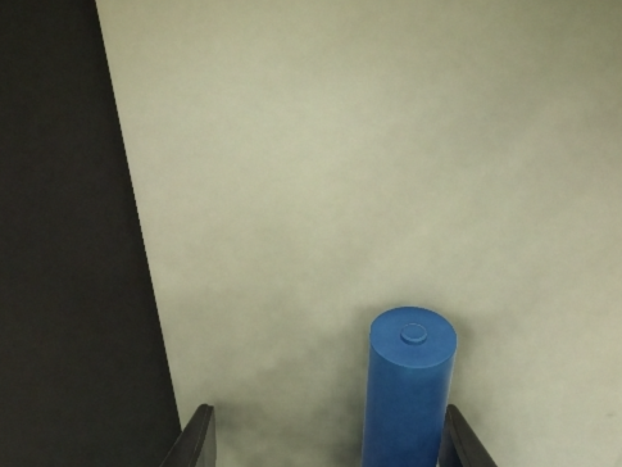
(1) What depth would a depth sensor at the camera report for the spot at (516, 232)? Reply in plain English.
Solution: Its depth is about 11.9 centimeters.
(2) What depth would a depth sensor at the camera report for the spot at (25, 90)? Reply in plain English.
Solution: Close to 11.3 centimeters.
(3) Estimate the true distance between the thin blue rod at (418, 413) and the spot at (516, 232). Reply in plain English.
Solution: About 3.5 centimeters, straight-line.
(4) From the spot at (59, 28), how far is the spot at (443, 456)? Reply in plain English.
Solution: My estimate is 10.2 centimeters.
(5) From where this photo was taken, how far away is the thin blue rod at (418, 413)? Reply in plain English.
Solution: I'd estimate 12.4 centimeters.
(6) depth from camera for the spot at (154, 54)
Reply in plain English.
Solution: I'd estimate 10.2 centimeters.
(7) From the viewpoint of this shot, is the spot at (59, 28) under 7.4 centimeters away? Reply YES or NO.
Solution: NO
